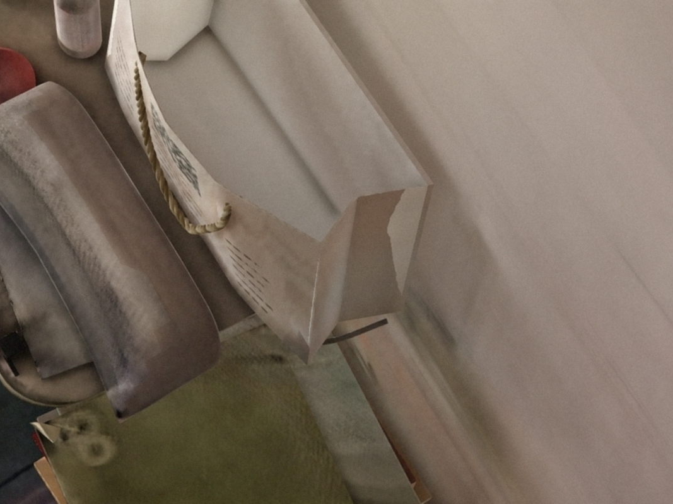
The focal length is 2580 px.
Input: is the spot at (238, 313) further away than 3.8 meters from cam
A: No B: Yes
Output: A
Input: Estimate the camera's range to the grey pouch at (132, 273).
A: 1.24 meters B: 1.75 meters
Output: B
Input: Estimate the distance between the camera and the white paper bag at (286, 241).
A: 2.59 meters B: 1.62 meters C: 1.01 meters
Output: B
Input: Camera-to-spot at (247, 60) range?
A: 1.80 meters B: 1.16 meters
Output: A
Input: Determine whether the spot at (17, 39) is positioned at a distance of less than 1.1 meters from the camera.
A: Yes B: No
Output: B
Input: The spot at (128, 226) — depth?
A: 3.35 meters B: 1.77 meters
Output: B
Input: More than 2.7 meters between the camera and the spot at (253, 232)?
A: No B: Yes
Output: A
